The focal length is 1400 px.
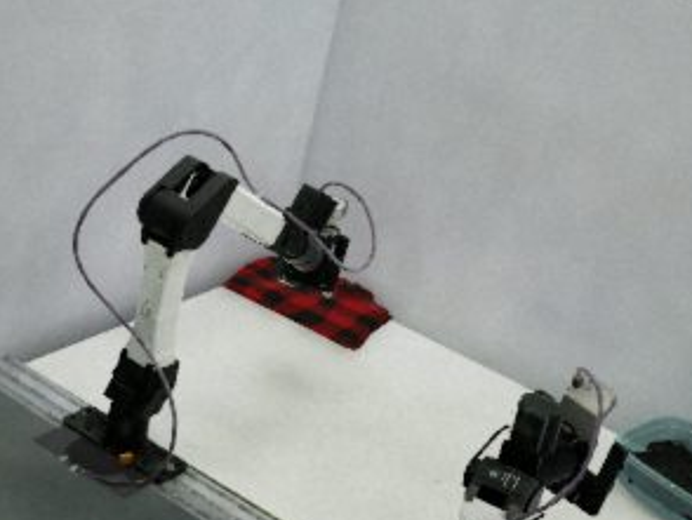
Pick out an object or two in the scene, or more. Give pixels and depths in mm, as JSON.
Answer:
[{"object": "blue plastic bin", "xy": [657, 427], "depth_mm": 2418}]

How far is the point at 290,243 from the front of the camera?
219.1cm

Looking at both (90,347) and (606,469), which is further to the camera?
(90,347)

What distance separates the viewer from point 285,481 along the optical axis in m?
2.144

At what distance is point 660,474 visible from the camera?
2.341 m

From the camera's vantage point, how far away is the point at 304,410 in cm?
234.2

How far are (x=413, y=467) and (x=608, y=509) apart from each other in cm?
32.1

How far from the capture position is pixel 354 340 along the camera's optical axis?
2.580m

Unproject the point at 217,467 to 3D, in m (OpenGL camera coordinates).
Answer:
(-0.194, -0.312, -2.139)

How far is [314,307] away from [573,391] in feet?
3.111

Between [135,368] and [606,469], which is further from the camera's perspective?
[135,368]

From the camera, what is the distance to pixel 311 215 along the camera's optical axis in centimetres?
224.6

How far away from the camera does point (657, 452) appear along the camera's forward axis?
7.868 feet

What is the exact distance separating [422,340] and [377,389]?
0.238 meters

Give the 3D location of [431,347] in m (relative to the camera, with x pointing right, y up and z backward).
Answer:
(0.162, -0.163, -2.649)

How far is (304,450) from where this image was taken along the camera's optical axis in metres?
2.232

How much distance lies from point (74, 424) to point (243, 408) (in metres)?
0.297
